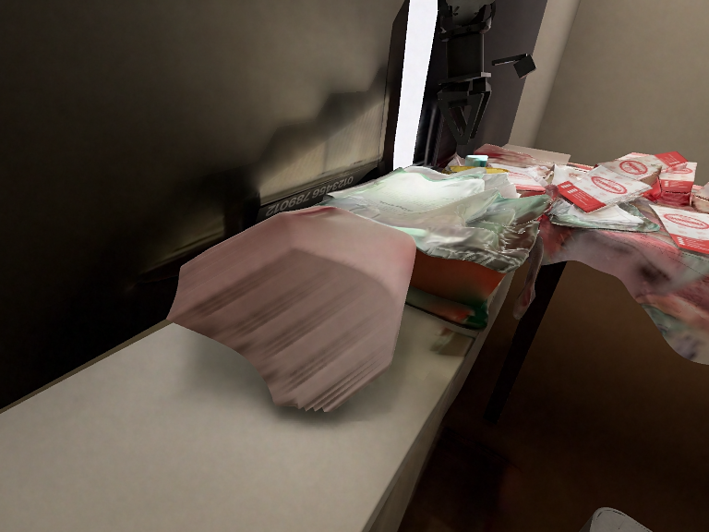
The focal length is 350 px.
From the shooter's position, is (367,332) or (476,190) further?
(476,190)

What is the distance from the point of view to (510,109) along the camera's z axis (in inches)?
52.10

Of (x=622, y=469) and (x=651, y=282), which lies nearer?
(x=651, y=282)

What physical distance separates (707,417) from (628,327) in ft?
1.62

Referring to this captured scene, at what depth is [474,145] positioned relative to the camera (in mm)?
1067

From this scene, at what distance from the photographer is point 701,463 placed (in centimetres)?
106.4

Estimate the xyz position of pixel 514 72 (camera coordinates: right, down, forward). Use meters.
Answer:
(0.544, -0.657, 1.188)

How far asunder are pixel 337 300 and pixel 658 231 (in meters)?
0.74

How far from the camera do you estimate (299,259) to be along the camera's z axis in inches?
10.12

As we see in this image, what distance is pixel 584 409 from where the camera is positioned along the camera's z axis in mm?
1206

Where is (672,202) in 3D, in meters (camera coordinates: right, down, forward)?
(0.765, -0.152, 0.841)

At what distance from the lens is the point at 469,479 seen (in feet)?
3.17

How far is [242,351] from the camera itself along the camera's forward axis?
10.18 inches

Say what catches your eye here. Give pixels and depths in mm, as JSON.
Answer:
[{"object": "crumpled plastic bag", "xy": [408, 211], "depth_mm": 458}]

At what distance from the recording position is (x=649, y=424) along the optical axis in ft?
3.85

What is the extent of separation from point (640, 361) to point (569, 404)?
49.1cm

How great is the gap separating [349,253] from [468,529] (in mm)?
927

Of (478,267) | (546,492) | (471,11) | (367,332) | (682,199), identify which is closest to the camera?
(367,332)
